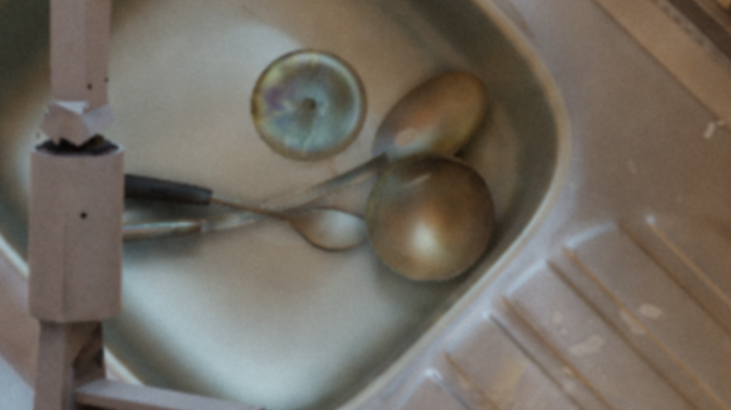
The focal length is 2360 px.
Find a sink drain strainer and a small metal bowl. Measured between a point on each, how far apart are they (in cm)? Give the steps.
Sink drain strainer: pixel (305, 119), depth ≈ 173.8 cm
Small metal bowl: pixel (420, 238), depth ≈ 171.0 cm
Offset in the image plane ≈ 11.9 cm
Depth offset = 173.8 − 171.0 = 2.8 cm
Total distance = √(offset in the image plane² + depth offset²) = √(11.9² + 2.8²) = 12.2 cm
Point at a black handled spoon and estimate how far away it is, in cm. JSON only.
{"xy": [333, 234], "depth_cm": 170.7}
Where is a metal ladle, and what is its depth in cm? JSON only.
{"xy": [446, 115], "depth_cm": 173.9}
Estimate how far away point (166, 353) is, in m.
1.663
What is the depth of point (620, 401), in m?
1.561
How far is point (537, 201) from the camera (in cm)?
162.5
